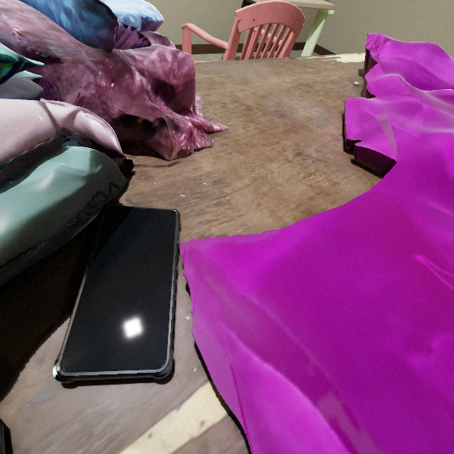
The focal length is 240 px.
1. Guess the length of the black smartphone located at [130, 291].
16.1 cm.
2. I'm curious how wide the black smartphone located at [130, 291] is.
8.0 cm.
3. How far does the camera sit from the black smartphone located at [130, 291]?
20.6 cm.
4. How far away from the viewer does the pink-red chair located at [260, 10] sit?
106.0 cm.
